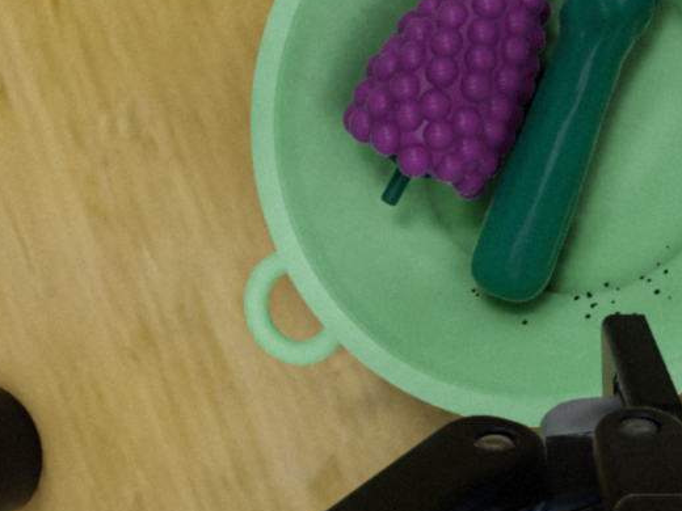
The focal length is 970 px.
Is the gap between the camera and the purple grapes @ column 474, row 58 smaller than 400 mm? Yes.
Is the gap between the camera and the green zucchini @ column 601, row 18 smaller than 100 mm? No.
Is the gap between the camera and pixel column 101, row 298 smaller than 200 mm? No.
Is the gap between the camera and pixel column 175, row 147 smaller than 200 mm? No.
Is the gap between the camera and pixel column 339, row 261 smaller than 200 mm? No.
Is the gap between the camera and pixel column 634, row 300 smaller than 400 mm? Yes.
